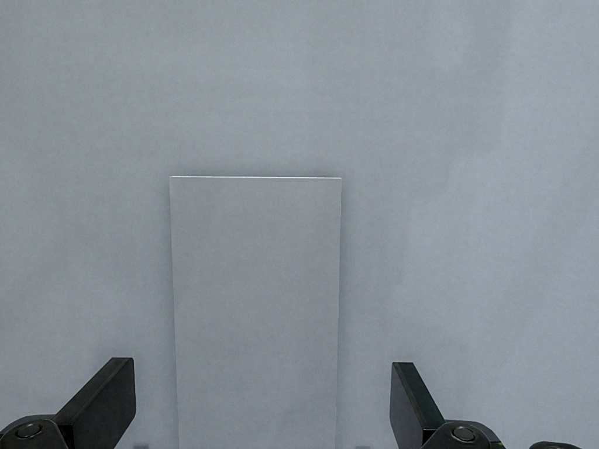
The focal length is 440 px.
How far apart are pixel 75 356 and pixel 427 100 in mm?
172

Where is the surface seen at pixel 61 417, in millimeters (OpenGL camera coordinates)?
(-59, -48, -110)

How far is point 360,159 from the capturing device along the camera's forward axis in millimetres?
166

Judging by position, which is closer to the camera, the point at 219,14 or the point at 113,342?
the point at 219,14

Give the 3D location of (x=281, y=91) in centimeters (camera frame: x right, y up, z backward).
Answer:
(-0.7, 4.9, -16.2)

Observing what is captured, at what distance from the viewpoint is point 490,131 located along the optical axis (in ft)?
0.537

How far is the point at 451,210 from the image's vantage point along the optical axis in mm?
169

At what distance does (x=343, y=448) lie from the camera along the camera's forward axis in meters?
0.185

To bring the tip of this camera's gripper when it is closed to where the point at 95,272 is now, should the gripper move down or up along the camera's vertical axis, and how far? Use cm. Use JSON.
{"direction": "up", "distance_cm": 3.3}

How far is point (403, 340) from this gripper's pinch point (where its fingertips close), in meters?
0.057

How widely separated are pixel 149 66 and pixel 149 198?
0.049m

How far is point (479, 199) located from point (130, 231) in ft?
0.443

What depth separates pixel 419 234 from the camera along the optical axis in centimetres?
17.0

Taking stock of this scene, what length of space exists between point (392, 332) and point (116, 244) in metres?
0.115

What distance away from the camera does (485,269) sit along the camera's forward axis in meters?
0.172

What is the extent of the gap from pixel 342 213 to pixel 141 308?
8.9 centimetres

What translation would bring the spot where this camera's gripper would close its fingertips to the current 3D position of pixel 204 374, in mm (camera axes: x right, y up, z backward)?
(-20, 2, 11)

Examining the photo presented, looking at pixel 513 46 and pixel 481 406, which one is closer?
pixel 513 46

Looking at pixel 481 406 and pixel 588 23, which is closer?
pixel 588 23

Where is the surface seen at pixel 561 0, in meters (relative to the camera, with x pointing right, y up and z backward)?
(0.093, 0.080, -0.156)

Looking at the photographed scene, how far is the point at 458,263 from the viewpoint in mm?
172

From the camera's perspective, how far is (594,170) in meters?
0.165

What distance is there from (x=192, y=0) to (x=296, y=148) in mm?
64

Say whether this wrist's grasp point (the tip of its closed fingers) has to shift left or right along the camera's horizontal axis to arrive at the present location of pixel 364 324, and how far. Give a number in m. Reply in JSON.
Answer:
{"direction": "right", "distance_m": 0.038}

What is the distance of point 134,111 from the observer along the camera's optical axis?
164 mm
